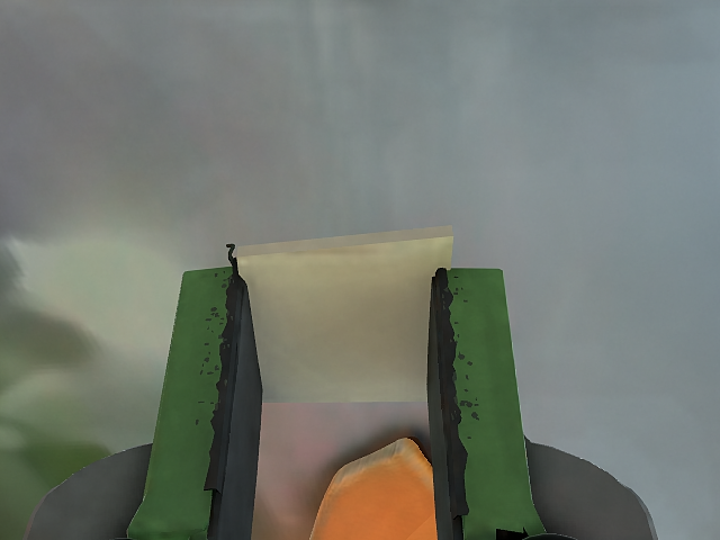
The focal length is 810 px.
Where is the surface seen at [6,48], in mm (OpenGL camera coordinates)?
(-79, 49, -180)

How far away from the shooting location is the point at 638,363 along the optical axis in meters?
0.244

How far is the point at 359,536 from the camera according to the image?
29.1 cm

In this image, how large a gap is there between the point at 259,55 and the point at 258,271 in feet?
0.295

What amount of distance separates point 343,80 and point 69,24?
2.39 inches

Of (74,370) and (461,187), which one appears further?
(74,370)

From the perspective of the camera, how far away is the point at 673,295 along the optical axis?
223mm

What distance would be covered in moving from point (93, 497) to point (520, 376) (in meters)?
0.187

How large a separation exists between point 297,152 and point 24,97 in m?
0.065

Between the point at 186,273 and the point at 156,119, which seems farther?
the point at 156,119

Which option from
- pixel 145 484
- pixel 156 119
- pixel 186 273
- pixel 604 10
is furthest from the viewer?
pixel 156 119

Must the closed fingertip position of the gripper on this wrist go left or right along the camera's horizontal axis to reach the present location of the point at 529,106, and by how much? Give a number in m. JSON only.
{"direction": "right", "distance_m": 0.041}

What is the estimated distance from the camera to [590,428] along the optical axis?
0.269 m

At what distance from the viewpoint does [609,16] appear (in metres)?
0.167

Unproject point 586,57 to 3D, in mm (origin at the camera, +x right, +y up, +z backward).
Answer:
(49, 46, -174)

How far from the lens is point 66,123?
19.3 centimetres

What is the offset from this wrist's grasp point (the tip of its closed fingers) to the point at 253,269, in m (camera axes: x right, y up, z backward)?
(-0.011, 0.007, 0.008)

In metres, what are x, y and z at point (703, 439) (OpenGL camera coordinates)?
(0.115, -0.057, -0.270)

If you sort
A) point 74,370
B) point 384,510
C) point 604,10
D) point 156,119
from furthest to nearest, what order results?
point 384,510, point 74,370, point 156,119, point 604,10

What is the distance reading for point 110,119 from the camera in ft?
0.628

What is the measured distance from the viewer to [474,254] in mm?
216

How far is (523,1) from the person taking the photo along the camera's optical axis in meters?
0.166

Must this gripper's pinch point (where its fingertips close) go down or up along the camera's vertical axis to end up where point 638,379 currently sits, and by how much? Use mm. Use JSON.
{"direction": "down", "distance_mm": 27}

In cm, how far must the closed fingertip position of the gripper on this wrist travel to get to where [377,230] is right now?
10.3

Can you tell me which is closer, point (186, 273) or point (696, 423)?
point (186, 273)

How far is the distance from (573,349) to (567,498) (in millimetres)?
166
